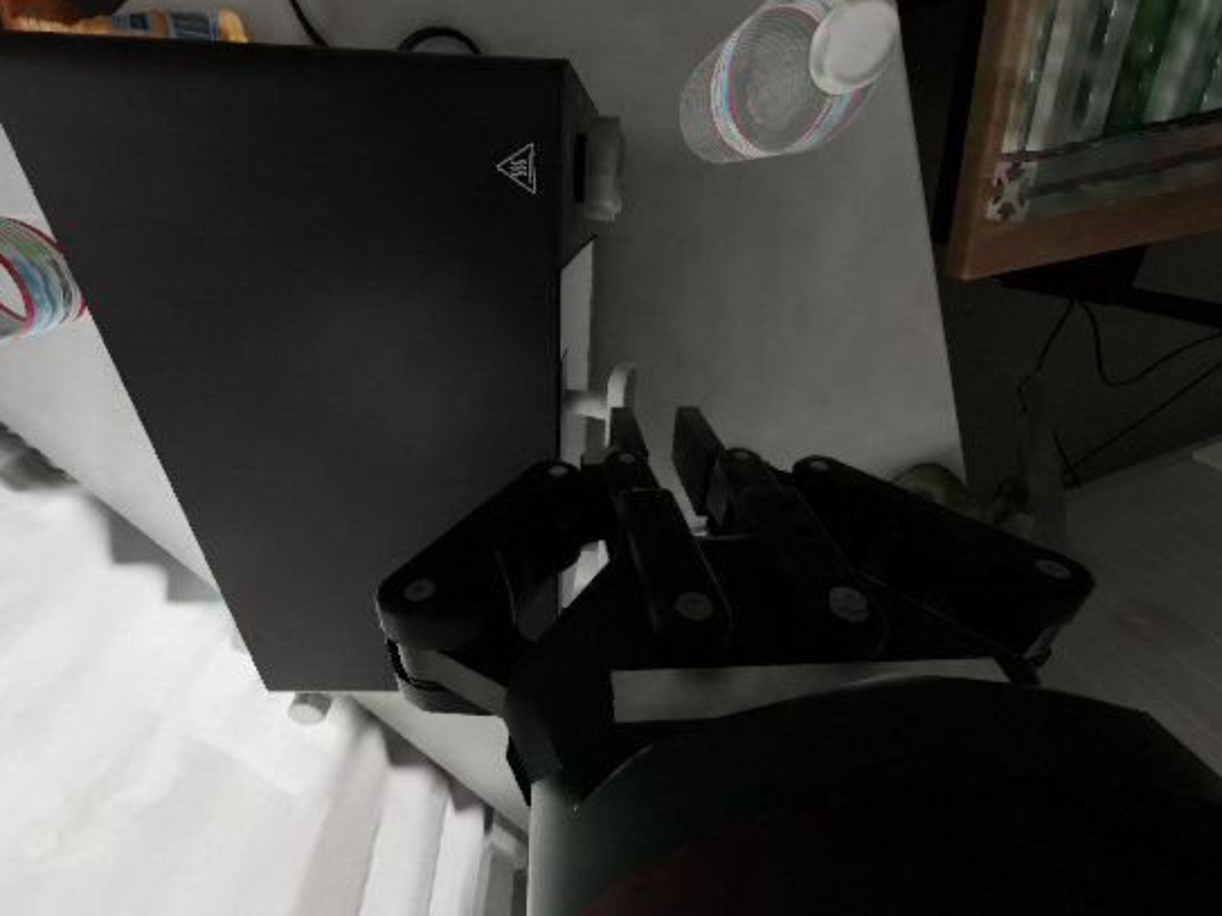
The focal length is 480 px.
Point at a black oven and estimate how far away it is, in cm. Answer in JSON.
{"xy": [307, 309], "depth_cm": 20.5}
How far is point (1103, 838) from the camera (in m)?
0.029
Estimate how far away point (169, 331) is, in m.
0.209
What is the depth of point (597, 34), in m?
0.319
